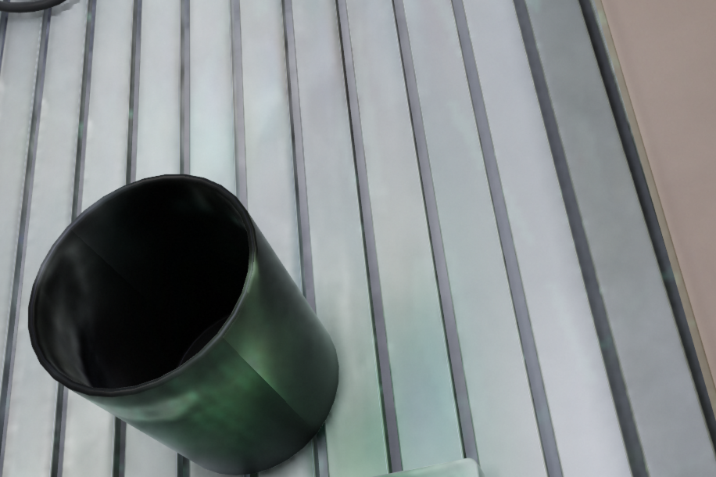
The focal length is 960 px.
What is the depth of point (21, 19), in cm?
58.8
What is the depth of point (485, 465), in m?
0.370
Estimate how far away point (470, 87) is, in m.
0.470
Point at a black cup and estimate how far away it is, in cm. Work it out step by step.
Pixel: (161, 286)
Opposite edges: (59, 236), (335, 398)
Size in pixels = sqrt((335 - 59)^2 + (398 - 236)^2) = 320 px
Real size ≈ 12.5 cm
Depth = focal length * real size / size in pixels = 960 * 12.5 / 320 = 37.5 cm
